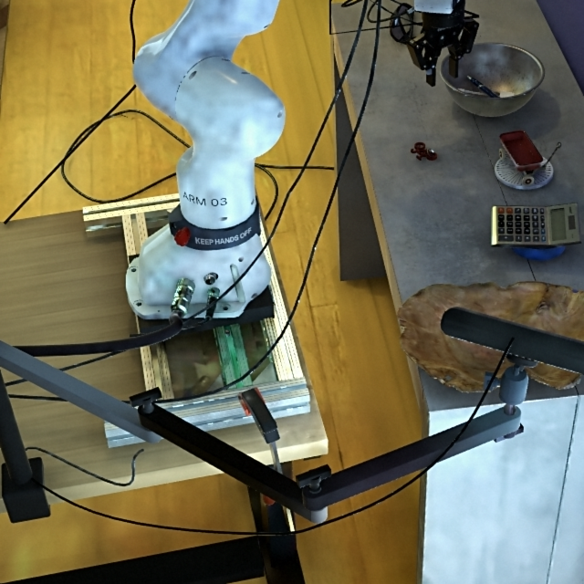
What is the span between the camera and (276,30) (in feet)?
13.138

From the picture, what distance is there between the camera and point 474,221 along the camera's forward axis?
2.032 meters

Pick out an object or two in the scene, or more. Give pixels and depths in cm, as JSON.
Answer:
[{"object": "red toy wagon", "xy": [528, 156], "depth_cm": 210.4}, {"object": "calculator", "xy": [548, 230], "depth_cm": 194.4}]

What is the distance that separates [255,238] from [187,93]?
28.1 centimetres

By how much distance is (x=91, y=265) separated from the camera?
6.408 feet

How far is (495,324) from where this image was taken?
119.4 cm

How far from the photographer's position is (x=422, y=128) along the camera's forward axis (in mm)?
2239

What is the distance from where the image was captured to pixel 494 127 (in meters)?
2.230

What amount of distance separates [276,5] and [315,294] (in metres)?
1.550

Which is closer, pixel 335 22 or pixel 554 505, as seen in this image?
pixel 554 505

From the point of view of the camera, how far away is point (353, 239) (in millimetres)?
2983

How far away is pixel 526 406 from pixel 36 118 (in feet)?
7.792

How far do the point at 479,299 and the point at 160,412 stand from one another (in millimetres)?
712

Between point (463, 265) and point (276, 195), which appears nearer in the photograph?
point (463, 265)

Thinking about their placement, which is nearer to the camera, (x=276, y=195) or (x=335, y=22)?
(x=335, y=22)

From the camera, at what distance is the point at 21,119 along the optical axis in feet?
12.107

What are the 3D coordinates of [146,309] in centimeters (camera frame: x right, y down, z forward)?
(-21.9, 2.7, 177.2)

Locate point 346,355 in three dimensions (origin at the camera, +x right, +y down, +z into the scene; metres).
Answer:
(0.132, 0.155, 2.877)
